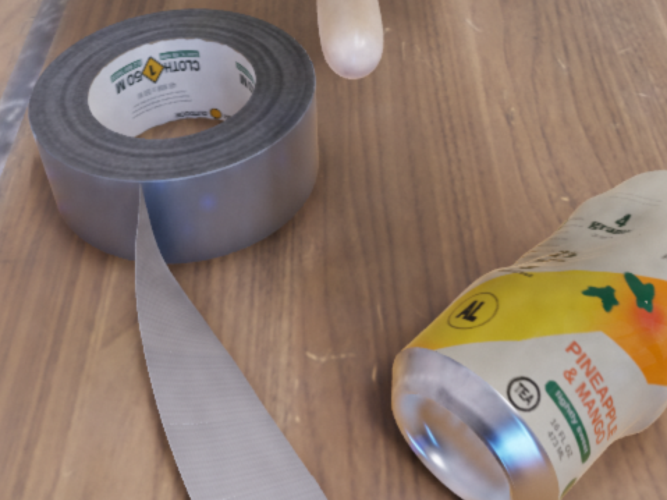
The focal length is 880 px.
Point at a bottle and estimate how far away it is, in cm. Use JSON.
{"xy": [599, 343], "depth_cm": 26.7}
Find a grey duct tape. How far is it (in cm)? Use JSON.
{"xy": [116, 185], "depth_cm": 36.5}
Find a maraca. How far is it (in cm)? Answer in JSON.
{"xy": [346, 10], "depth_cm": 23.8}
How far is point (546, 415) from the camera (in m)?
0.257
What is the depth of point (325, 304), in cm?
37.3
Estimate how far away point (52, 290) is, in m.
0.391
